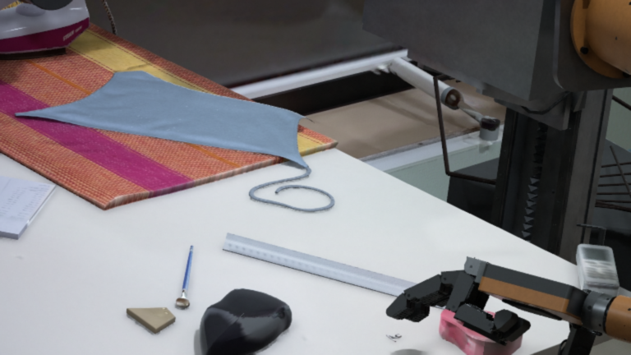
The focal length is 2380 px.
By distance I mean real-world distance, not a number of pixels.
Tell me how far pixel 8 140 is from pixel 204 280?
488 mm

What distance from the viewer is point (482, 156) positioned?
507.1cm

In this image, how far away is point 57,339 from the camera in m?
2.905

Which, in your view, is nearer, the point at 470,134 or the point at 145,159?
the point at 145,159

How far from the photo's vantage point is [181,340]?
2.937 metres

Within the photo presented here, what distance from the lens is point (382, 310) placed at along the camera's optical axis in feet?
10.090

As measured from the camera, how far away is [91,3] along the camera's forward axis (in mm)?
4668

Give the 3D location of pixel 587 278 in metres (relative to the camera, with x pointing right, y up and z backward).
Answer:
(0.364, -0.135, -3.181)

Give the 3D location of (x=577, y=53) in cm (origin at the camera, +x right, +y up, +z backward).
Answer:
(35.7, 17.0, -324.4)

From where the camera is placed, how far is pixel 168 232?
3229mm

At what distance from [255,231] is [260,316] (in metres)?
0.339

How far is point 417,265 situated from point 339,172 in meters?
0.316

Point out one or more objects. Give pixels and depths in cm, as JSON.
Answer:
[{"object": "tan trapezoid block", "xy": [162, 318], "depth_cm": 296.7}, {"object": "grey string", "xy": [330, 196], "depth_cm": 339.2}, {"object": "blue-grey cloth", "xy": [146, 97], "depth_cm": 365.8}, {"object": "grey ruler", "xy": [317, 269], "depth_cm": 315.2}]

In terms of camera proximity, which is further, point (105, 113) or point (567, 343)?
point (105, 113)

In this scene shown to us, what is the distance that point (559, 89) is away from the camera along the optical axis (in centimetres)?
337.4

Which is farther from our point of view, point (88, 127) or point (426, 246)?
point (88, 127)

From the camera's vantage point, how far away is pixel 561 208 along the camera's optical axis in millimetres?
3658

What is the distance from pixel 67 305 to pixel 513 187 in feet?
3.264
